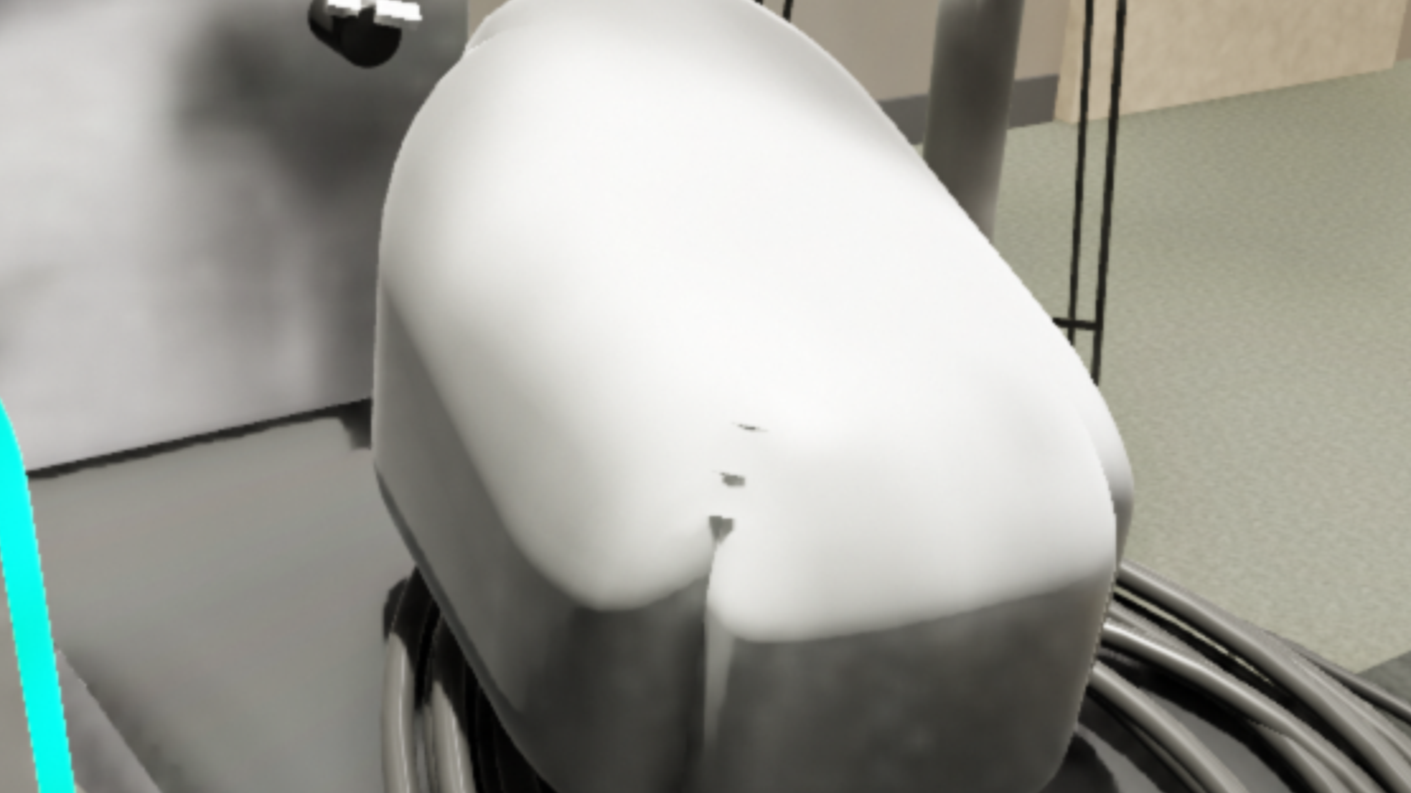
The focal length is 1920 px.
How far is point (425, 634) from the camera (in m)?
0.38
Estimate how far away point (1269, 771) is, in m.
0.36
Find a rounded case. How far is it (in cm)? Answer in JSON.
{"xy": [730, 486], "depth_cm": 27.3}
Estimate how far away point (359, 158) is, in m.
0.43
